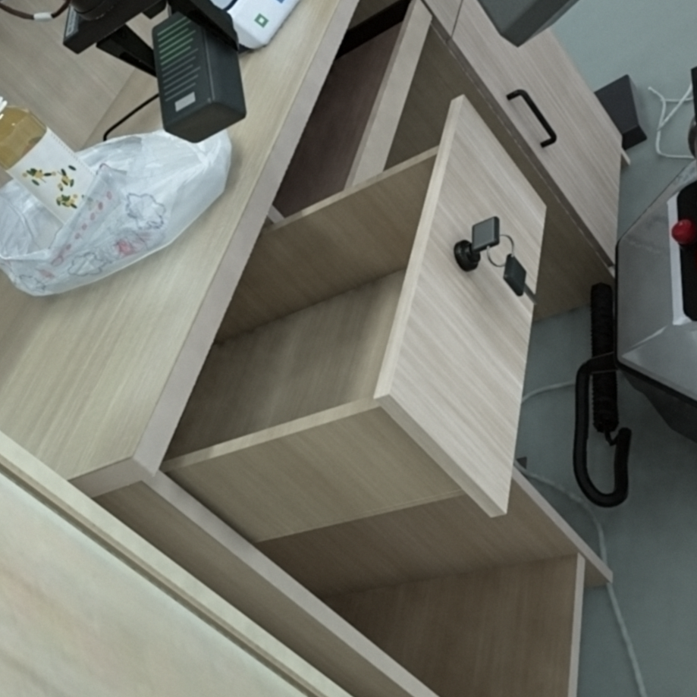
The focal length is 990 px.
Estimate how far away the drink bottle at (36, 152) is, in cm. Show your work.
Physical span ~ 6.1 cm
Edges: (13, 178), (54, 133)
Apparent span = sqrt((54 - 13)**2 + (178 - 133)**2) = 61 px
Depth = focal length * physical span / apparent span = 990 * 6.1 / 61 = 99.0 cm
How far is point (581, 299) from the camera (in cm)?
162.3
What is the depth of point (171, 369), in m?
0.720
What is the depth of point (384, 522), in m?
1.250
